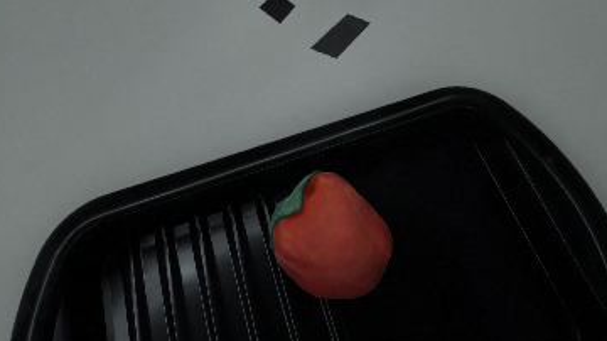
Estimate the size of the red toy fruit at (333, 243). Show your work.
Actual span ≈ 5.3 cm
Edge pixels: (287, 197), (375, 286)
Span in the image = sqrt((375 - 287)^2 + (286 - 197)^2) = 125 px
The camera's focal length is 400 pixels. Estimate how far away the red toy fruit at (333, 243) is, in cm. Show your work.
Depth = focal length * actual span / span in the image = 400 * 5.3 / 125 = 17.0 cm
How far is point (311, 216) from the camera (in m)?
0.157
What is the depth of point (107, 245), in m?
0.194
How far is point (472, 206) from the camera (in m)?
0.208
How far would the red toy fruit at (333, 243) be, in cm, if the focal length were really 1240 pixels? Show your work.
Depth = focal length * actual span / span in the image = 1240 * 5.3 / 125 = 52.6 cm
